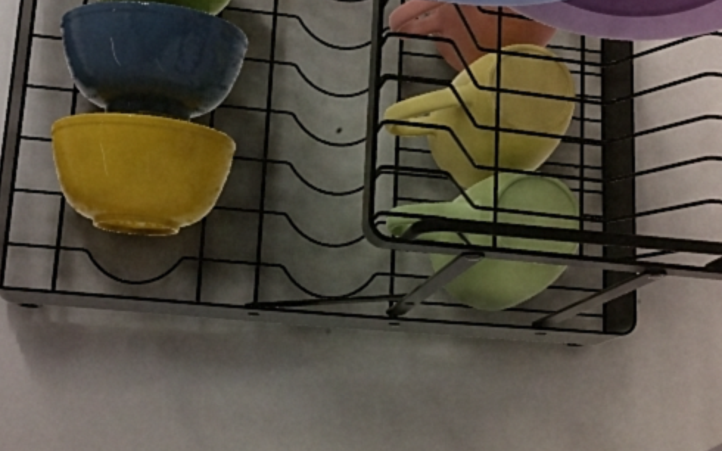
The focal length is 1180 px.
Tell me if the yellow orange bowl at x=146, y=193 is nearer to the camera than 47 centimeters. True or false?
false
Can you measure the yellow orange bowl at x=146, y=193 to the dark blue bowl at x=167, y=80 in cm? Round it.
7 centimeters
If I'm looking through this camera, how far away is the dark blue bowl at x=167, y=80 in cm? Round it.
70 centimeters
